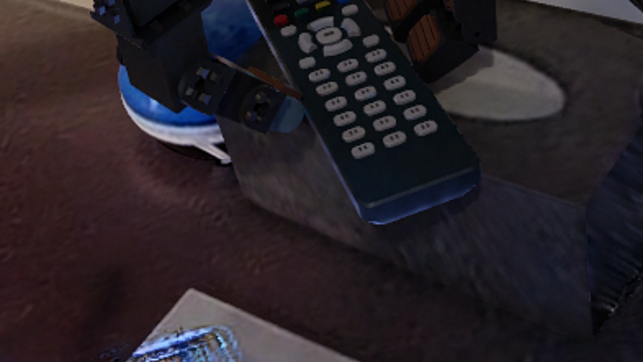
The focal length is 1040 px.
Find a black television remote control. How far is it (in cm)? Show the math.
Location: (334, 27)
Edges: (306, 116), (409, 61)
Apparent size = √((409 - 306)² + (116 - 61)²) = 117 px
True size ≈ 4.7 cm
Depth = focal length × true size / apparent size = 1040 × 4.7 / 117 = 41.8 cm
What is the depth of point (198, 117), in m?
0.52
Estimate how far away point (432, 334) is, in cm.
44.0
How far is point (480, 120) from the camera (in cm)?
42.4
